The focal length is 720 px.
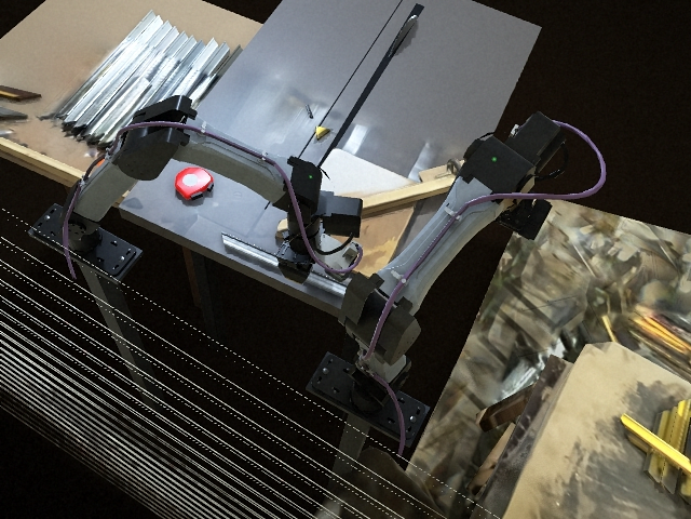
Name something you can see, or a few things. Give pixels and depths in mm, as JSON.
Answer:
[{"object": "gold moulding strip", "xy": [677, 443], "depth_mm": 1360}, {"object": "silver metal moulding strip", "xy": [254, 254], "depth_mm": 1415}]

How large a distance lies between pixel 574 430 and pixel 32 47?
4.818 ft

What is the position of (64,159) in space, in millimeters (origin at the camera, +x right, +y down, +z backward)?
(-602, -214, -1548)

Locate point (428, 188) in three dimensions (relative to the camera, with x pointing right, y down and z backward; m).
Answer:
(0.172, -0.147, -1.504)

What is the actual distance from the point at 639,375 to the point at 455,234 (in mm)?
773

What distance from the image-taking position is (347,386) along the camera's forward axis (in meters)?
1.283

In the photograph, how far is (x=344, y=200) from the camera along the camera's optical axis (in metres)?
1.197

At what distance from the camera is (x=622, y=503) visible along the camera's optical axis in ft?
4.310

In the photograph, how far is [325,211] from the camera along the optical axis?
1185 millimetres

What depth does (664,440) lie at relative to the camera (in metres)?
1.362

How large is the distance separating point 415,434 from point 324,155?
0.635m

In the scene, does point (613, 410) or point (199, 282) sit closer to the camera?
point (613, 410)

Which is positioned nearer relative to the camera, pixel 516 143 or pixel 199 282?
pixel 516 143

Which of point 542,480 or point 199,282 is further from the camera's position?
point 199,282

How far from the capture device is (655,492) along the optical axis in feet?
4.357

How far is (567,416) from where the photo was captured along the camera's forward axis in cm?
138.6

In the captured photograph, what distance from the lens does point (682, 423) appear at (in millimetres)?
1381

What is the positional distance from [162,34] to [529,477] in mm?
1284
